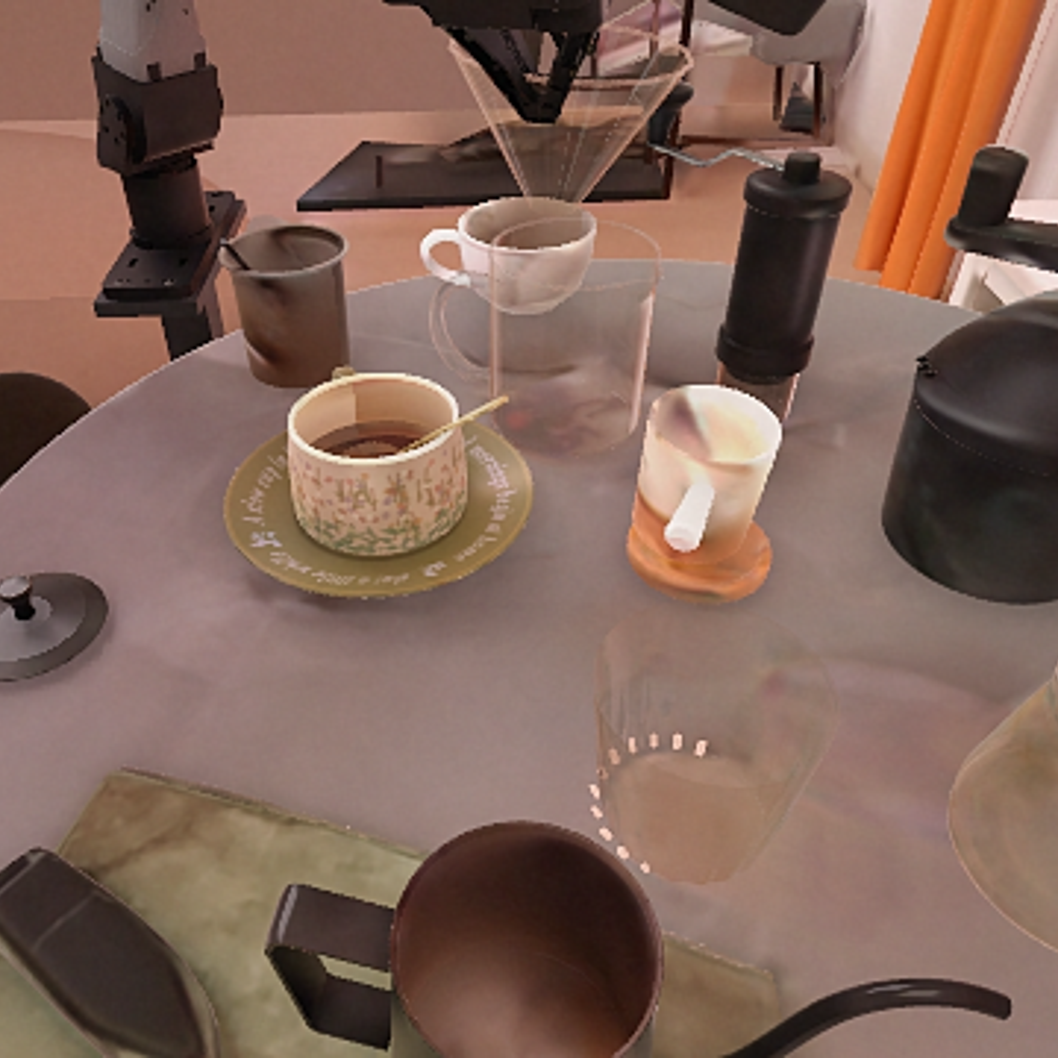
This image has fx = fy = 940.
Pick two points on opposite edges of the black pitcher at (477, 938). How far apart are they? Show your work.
Actual span ≈ 10.6 cm
Edges: (267, 938), (660, 938)
Span in the image = 660 - 267 = 393 px
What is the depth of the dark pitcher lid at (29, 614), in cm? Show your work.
Actual span ≈ 4.9 cm
Edges: (29, 576), (29, 678)
Span in the image = 678 - 576 = 102 px
Depth = focal length × actual span / span in the image = 940 × 4.9 / 102 = 45.2 cm
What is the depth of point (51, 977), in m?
0.305
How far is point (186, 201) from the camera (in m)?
0.753
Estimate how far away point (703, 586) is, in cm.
46.4
